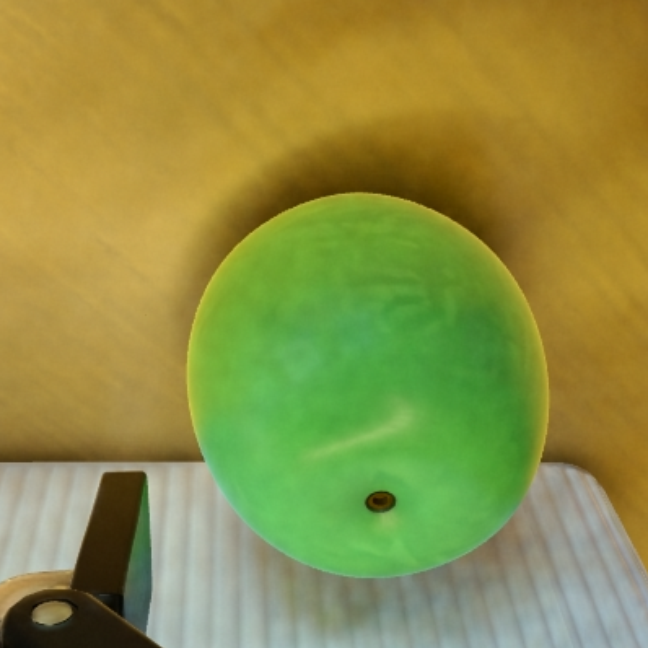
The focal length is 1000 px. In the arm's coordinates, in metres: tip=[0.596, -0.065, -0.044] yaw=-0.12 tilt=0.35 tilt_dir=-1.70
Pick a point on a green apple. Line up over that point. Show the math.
Green apple: at (352, 305)
Spot straight below the gripper: (393, 440)
Offset right in the image ~ -0.007 m
Offset up in the image ~ 0.017 m
Image right, in the arm's axes = (cos(yaw), sin(yaw)) = (cos(-0.12), sin(-0.12)) = (0.993, -0.120)
Image up, in the arm's axes = (-sin(yaw), cos(yaw)) = (0.120, 0.993)
Move = offset right * image right + offset up * image up = -0.007 * (0.993, -0.120) + 0.017 * (0.120, 0.993) = (-0.005, 0.018) m
New position = tip + move = (0.596, -0.065) + (-0.005, 0.018) = (0.591, -0.047) m
Length of the move = sqrt((-0.005)**2 + 0.018**2) = 0.019 m
Lined up before the move (within 0.02 m)? 0.019 < 0.02, so yes
